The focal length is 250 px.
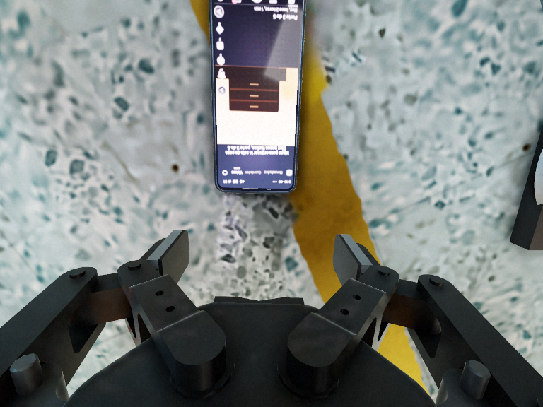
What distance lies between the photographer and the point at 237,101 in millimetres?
216

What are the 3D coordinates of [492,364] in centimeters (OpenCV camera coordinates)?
(5.6, 4.1, 6.4)

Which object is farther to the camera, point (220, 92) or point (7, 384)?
point (220, 92)

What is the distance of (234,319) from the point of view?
0.253ft

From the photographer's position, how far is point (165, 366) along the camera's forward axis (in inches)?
2.42

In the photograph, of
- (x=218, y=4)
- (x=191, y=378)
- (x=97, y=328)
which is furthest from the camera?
(x=218, y=4)

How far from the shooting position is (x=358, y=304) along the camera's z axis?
77mm

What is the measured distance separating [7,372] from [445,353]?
11.8cm

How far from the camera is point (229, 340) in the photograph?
6.9 cm

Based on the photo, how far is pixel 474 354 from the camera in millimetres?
67

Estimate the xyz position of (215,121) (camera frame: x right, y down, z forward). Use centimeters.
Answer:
(-4.9, -7.1, 22.0)

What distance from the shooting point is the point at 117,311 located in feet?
0.32

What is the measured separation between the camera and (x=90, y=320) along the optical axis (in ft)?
0.31

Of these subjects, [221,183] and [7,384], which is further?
[221,183]

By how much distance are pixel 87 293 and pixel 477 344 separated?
125mm

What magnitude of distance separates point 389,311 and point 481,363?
38 millimetres

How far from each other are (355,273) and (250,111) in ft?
0.53
